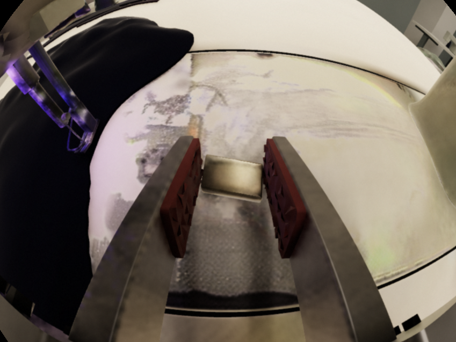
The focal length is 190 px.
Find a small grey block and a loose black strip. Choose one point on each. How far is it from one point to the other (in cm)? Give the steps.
Small grey block: at (226, 182), depth ≈ 7.1 cm
Loose black strip: at (88, 21), depth ≈ 23.2 cm
Gap across the image ≈ 48.9 cm
Depth gap = 23.2 - 7.1 = 16.1 cm
Total distance = sqrt(gap across the image^2 + depth gap^2) = sqrt(48.9^2 + 16.1^2) = 51.5 cm
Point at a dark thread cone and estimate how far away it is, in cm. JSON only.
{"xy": [108, 4], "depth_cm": 27.0}
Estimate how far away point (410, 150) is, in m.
0.104
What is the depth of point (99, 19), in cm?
23.1
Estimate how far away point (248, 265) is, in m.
0.077
